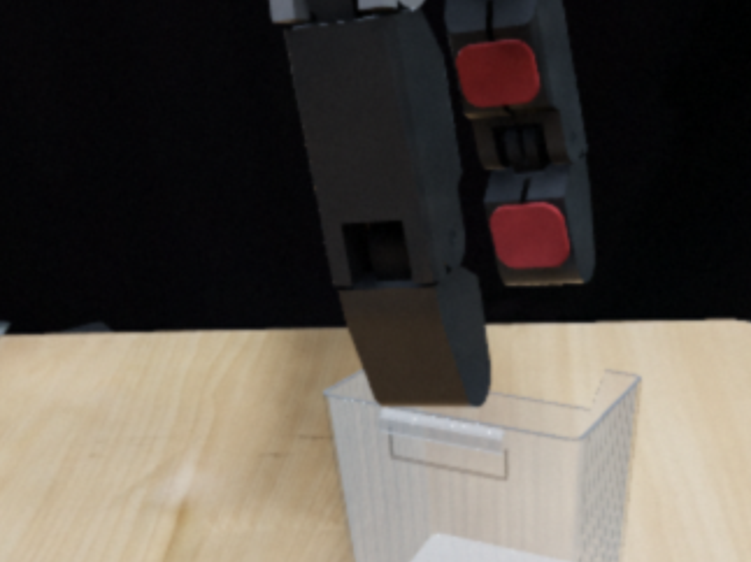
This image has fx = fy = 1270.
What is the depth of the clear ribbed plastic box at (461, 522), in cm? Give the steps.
Actual size ≈ 12.3 cm
Edges: (344, 522), (627, 522)
Apparent size = 627 − 344 = 283 px
Depth = focal length × actual size ÷ apparent size = 1270 × 12.3 ÷ 283 = 55.2 cm
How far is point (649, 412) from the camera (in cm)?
72.5
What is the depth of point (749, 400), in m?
0.735
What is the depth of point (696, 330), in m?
0.823
